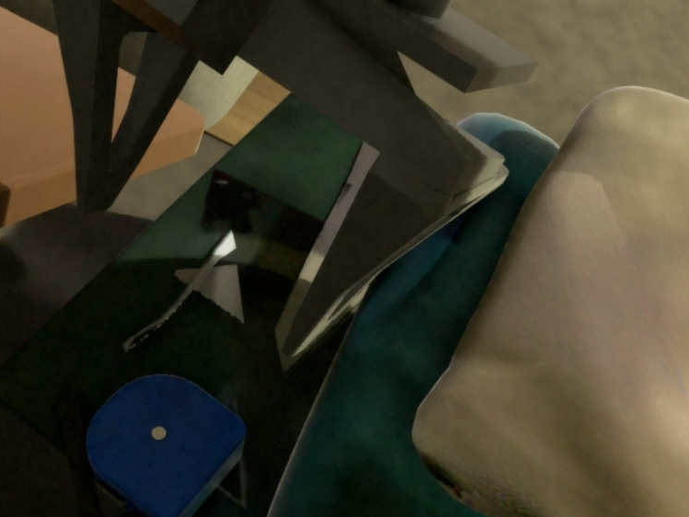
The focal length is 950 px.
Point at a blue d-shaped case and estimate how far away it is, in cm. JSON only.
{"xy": [132, 462], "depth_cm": 40.8}
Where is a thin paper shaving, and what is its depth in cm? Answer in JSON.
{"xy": [215, 256], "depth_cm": 48.7}
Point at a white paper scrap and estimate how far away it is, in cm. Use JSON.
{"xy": [227, 288], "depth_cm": 48.2}
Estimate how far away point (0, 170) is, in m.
0.373
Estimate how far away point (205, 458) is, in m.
0.413
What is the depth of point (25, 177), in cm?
37.7
